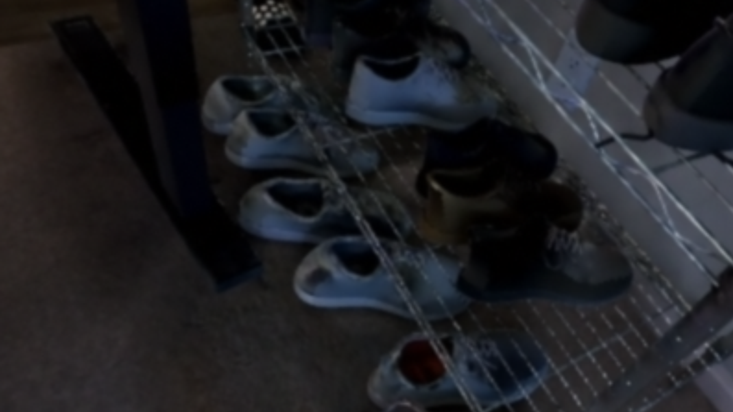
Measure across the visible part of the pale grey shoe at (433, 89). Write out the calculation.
Physical size ≈ 24.3 cm
Opposite edges: (350, 85), (492, 93)
Size in the image = sqrt((492 - 350)^2 + (93 - 85)^2) = 142 px
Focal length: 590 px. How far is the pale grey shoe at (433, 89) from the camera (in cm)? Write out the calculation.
Depth = focal length * physical size / size in the image = 590 * 24.3 / 142 = 101.0 cm
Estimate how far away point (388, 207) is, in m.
0.993
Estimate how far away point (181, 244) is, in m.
0.938
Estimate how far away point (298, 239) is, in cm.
98.1
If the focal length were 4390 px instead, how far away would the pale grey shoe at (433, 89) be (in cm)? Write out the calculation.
Depth = focal length * physical size / size in the image = 4390 * 24.3 / 142 = 751.2 cm
